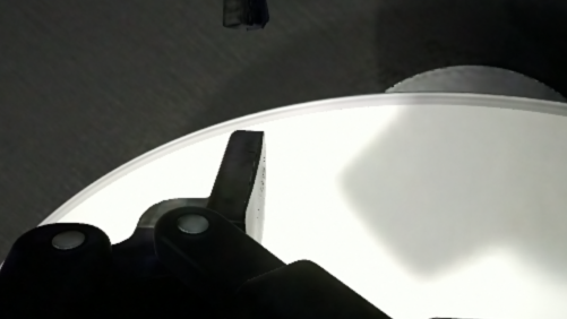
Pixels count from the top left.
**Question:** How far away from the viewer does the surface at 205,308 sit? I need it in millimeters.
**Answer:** It's about 115mm away.

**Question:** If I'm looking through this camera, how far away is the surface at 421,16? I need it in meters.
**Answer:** I'd estimate 1.458m.

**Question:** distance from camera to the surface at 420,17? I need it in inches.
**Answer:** Estimated at 57.5in.

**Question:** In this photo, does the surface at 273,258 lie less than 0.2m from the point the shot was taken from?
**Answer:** yes

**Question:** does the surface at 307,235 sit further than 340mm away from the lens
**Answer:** yes

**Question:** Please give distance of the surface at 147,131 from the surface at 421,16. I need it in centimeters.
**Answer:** Just about 68.3cm.

